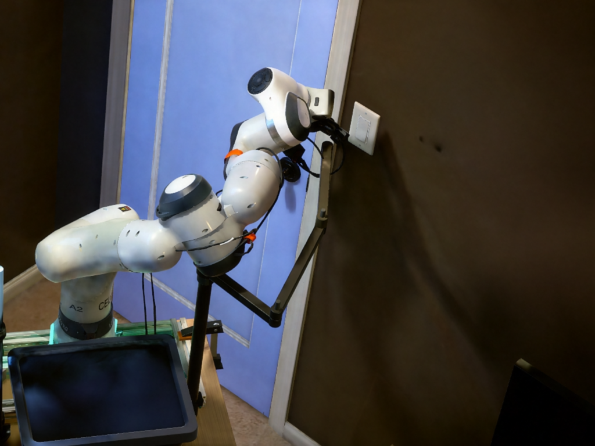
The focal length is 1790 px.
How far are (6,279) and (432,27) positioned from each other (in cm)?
182.0

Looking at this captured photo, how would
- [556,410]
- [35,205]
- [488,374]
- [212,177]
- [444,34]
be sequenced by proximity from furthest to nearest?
[35,205] > [212,177] > [488,374] > [444,34] > [556,410]

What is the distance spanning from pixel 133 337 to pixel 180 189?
42.6cm

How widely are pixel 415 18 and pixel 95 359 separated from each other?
3.311 feet

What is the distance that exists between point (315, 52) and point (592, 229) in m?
0.79

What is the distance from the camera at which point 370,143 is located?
4179 mm

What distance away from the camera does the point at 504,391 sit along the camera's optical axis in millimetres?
4293

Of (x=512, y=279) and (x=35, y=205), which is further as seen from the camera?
(x=35, y=205)

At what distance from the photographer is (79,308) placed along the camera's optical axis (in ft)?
12.76

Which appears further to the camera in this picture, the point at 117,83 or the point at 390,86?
the point at 117,83

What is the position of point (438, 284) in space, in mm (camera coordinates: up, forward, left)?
(-146, 4264, -336)

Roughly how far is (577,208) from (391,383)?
0.90 m

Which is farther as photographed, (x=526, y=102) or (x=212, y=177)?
(x=212, y=177)

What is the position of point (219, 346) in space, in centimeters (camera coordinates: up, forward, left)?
(-34.3, 499.1, 21.6)

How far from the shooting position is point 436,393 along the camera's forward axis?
4.46 m

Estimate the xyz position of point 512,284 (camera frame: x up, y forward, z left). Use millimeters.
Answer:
(-140, 4101, -491)

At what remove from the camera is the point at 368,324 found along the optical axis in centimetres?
450.7

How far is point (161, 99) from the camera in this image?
15.213 feet

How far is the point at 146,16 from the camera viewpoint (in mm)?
4505

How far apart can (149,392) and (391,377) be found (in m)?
0.99

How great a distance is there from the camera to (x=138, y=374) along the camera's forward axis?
12.343ft

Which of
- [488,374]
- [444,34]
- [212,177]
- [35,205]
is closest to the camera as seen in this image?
[444,34]

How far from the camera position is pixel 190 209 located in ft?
11.67
